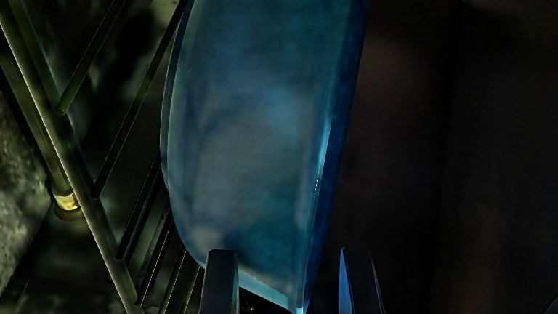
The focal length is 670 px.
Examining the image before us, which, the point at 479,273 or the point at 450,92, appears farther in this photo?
the point at 450,92

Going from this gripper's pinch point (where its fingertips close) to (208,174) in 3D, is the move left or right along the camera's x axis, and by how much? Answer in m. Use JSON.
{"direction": "left", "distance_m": 0.018}

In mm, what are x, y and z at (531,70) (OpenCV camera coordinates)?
(60, -21, 159)

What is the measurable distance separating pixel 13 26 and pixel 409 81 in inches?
10.03

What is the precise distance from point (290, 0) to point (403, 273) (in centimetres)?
15.7

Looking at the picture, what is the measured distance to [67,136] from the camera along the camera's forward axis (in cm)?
11.8

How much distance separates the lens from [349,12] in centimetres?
13.4

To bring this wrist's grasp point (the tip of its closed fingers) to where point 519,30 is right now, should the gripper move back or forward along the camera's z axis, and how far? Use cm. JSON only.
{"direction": "forward", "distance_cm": 2.1}

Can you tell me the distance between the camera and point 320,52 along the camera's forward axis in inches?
5.34

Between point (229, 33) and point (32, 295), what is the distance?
164 mm

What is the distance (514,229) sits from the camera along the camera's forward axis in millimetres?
146

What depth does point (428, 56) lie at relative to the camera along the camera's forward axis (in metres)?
0.339

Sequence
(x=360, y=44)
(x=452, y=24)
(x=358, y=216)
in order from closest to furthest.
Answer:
(x=360, y=44)
(x=358, y=216)
(x=452, y=24)

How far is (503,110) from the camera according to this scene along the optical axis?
7.20 inches

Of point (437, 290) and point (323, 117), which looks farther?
point (437, 290)

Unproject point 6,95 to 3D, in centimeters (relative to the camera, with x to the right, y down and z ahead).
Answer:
(-9.9, -2.2, 24.6)

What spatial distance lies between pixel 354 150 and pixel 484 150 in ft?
0.353

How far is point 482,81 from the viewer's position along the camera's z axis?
0.232 metres

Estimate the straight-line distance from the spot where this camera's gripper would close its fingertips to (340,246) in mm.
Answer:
116

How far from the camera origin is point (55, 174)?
0.865ft

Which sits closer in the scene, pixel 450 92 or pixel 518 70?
pixel 518 70

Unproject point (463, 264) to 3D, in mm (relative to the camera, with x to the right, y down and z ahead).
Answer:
(55, 32, 200)

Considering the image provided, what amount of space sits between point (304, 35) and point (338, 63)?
0.034 feet

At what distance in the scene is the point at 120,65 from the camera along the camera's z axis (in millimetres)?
334

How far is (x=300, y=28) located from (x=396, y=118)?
0.184m

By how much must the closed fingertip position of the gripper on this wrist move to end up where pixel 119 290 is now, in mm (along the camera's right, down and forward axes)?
(-43, 4, 7)

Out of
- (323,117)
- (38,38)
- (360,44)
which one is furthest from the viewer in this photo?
(38,38)
